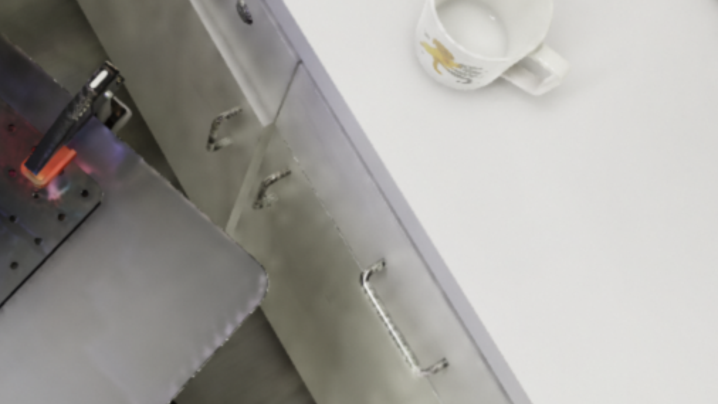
Which has more distance from the camera: the white mug at (474, 21) or the point at (205, 70)? Answer: point at (205, 70)
Which is farther away in this picture, the point at (389, 386) or the point at (649, 386)? Answer: point at (389, 386)
How much distance separates the camera from the point at (459, 356)? [cm] Digits only. Answer: 102.6
From where this photo was taken, how far away is the point at (471, 284)? [cm] Digits only. Answer: 94.5
